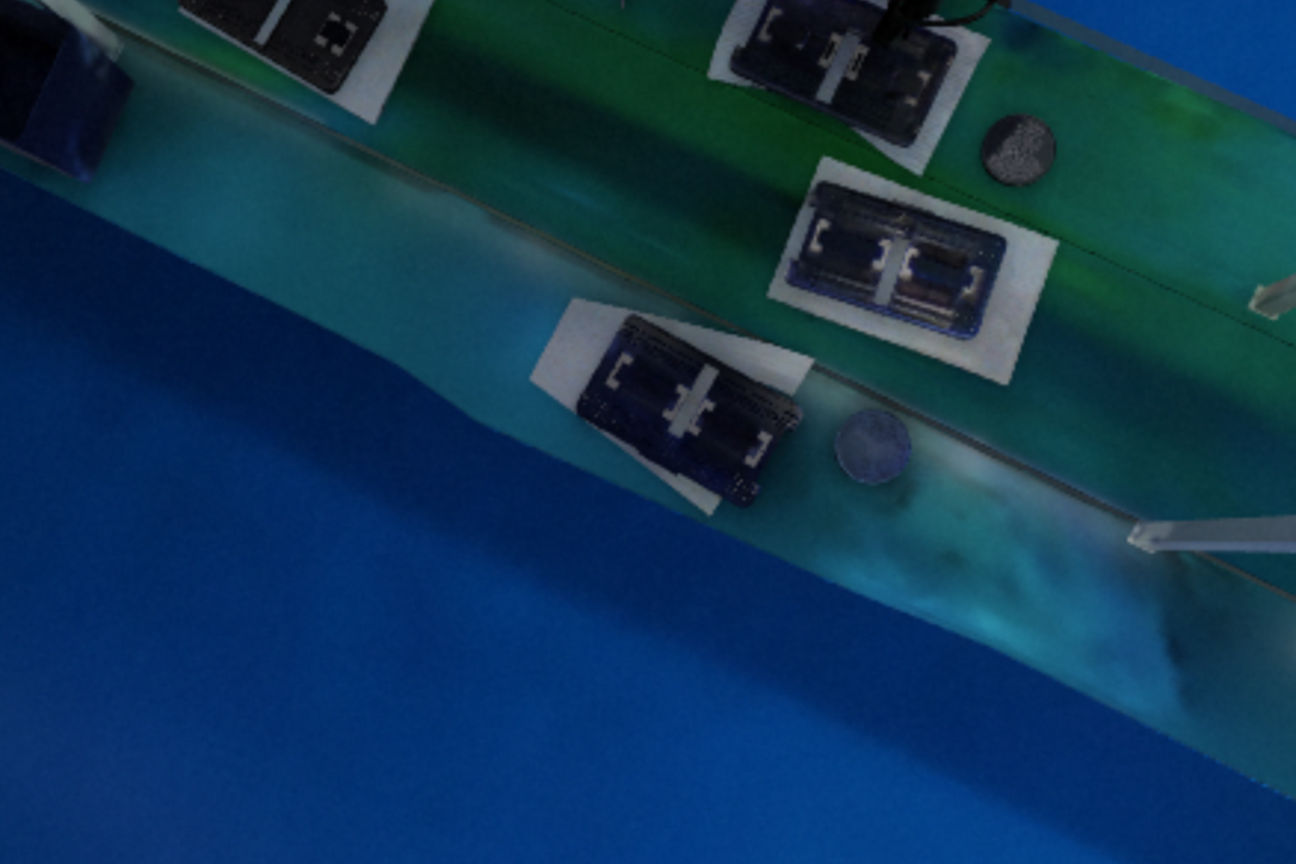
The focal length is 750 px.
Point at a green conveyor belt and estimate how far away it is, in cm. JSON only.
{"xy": [548, 87], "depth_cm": 109.2}
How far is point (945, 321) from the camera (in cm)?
104.0
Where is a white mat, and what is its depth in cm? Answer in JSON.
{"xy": [581, 318], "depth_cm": 107.3}
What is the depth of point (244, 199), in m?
1.110
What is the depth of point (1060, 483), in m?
1.042
